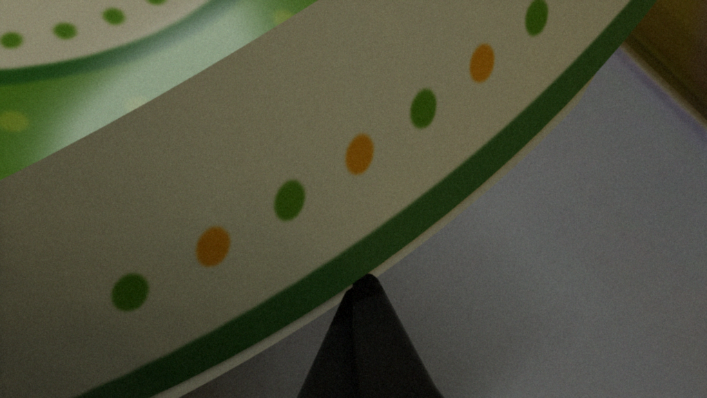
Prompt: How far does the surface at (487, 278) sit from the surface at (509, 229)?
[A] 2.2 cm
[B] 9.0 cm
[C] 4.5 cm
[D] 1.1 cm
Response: [A] 2.2 cm

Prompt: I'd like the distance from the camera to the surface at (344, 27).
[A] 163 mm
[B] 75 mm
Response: [B] 75 mm

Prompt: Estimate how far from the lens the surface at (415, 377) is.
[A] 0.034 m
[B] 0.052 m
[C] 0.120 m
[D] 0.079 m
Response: [D] 0.079 m

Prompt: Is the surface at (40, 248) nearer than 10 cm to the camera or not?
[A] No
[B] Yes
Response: [B] Yes

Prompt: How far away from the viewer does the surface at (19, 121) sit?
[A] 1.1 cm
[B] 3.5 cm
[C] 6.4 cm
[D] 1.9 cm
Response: [C] 6.4 cm

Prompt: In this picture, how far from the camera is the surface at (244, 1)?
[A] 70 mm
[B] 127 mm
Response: [A] 70 mm

